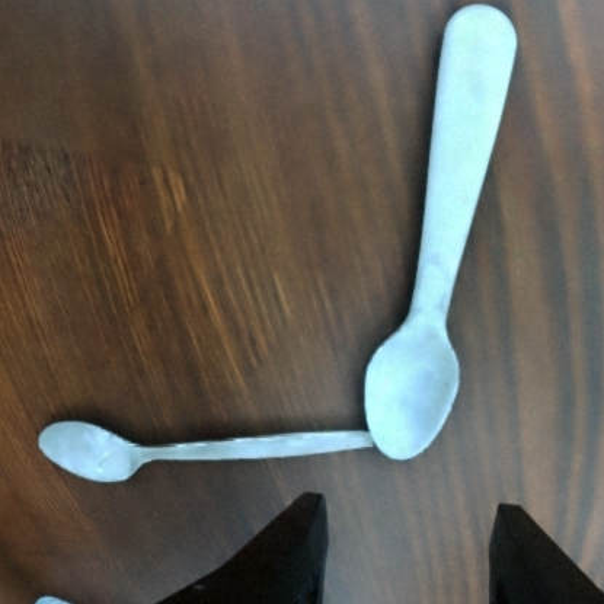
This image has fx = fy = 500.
[request] Which has the larger depth value, the white spoon at column 473, row 112 or the spot at pixel column 90, row 434?
[reply] the spot at pixel column 90, row 434
[request] Can you tell me which is farther away, the spot at pixel column 77, row 108 or the spot at pixel column 18, row 315?
[reply] the spot at pixel column 18, row 315
[request] Okay, the spot at pixel column 26, row 195 versus the spot at pixel column 235, row 470: which one's closer to the camera?
[reply] the spot at pixel column 26, row 195
[request] 30 centimetres — is the spot at pixel column 207, row 371 closer than that to the camera? True or false?
[reply] true
[request] From the camera, how far is the spot at pixel column 34, row 89? (in centimeters)
[reply] around 16.6 centimetres
[request] From the spot at pixel column 26, row 195, how far is the white spoon at column 473, row 112? (in centimeters)
[reply] around 16.7 centimetres
[request] What's the distance between the spot at pixel column 207, row 371 and the spot at pixel column 90, row 434? (in centimeters)
[reply] around 6.6 centimetres
